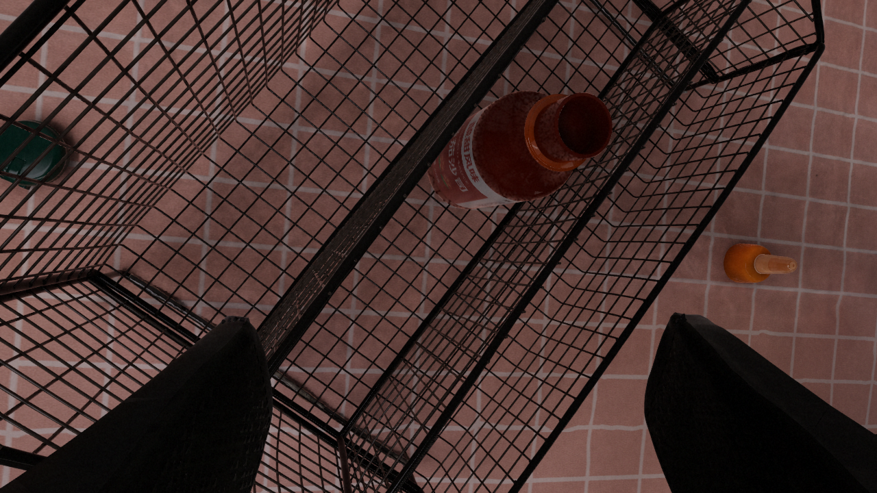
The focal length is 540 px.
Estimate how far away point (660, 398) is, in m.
0.088
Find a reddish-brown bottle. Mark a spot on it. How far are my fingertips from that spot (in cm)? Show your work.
Where the fingertips would meet: pixel (458, 363), depth ≈ 9.3 cm
Reddish-brown bottle: pixel (566, 129), depth ≈ 21.3 cm
Ahead = object depth - fingertip depth = 21.3 - 9.3 = 12.0 cm
Right of the fingertips ≈ 4.8 cm
Down from the fingertips ≈ -6.7 cm
Total distance = sqrt(ahead^2 + right^2 + down^2) = sqrt(12.0^2 + 4.8^2 + (-6.7)^2) = 14.6 cm
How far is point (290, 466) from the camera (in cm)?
35.1
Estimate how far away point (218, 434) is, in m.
0.074
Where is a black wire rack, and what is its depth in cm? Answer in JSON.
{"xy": [512, 45], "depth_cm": 17.6}
